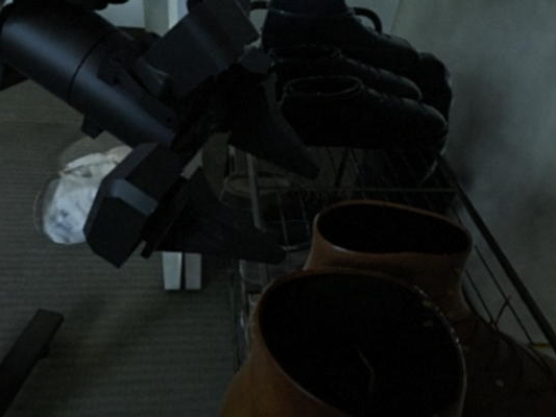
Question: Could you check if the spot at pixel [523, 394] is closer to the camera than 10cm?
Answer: nope

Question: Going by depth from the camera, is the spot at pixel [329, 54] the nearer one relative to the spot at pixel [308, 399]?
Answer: nope

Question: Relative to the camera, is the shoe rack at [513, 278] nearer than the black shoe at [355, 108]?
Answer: yep

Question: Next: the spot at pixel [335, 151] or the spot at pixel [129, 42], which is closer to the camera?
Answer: spot at pixel [129, 42]

